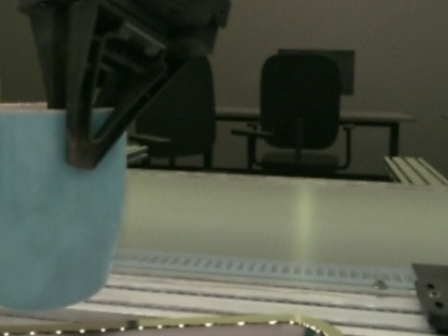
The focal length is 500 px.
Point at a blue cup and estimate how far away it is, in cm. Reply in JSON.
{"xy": [21, 235], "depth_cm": 24.0}
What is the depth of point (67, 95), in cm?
23.8
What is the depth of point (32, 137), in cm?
23.7
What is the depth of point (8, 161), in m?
0.237
